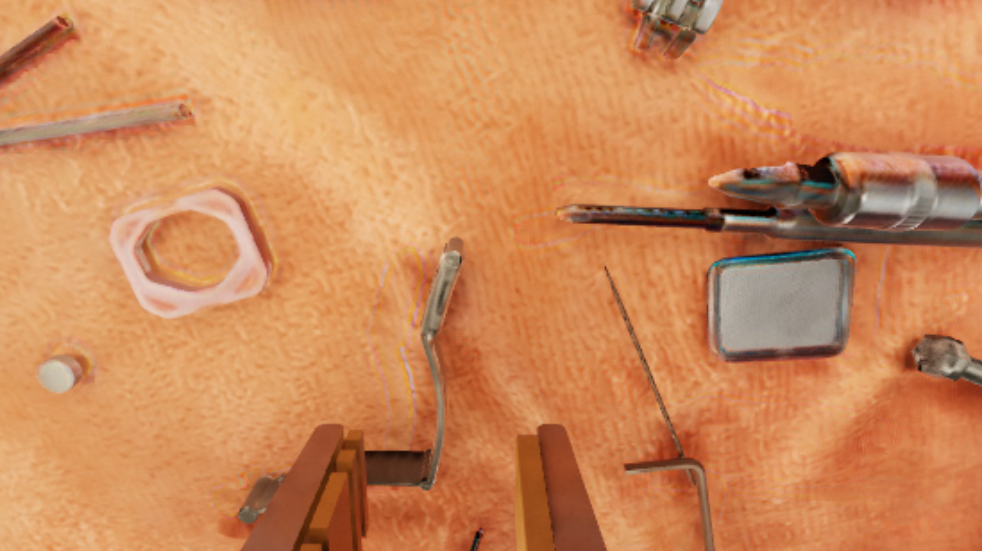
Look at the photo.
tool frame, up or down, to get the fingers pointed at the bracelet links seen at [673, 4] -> up
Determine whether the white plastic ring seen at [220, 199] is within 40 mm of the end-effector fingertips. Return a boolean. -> false
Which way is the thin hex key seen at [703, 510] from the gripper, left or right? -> right
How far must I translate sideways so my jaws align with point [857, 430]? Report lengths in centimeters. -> right by 7.6 cm
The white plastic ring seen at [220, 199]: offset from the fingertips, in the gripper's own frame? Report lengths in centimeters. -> left by 3.7 cm, up by 3.7 cm, forward by 1.7 cm
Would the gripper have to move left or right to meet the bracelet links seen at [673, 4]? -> right
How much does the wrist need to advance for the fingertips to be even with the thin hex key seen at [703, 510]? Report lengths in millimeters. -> 17 mm
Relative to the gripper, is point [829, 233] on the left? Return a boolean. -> false
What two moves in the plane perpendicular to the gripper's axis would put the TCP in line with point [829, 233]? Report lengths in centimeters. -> right by 6.1 cm, up by 3.2 cm
